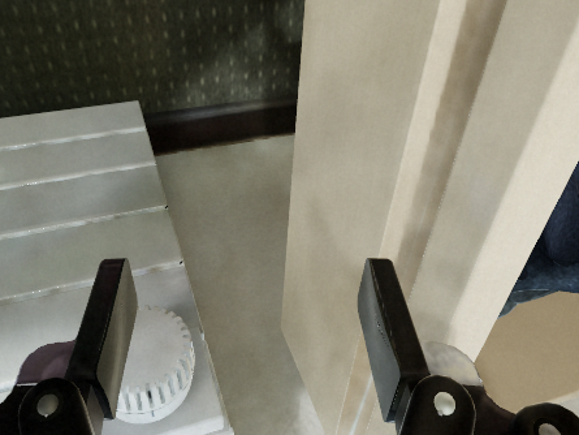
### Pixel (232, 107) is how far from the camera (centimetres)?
Maybe 81.2 cm.

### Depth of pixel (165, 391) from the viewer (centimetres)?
About 25.8 cm.

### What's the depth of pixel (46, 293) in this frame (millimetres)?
354 mm, roughly.

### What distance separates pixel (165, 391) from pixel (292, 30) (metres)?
It comes to 0.663 m.

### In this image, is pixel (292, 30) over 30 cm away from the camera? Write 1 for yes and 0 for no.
1

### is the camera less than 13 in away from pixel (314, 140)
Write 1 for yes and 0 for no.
1

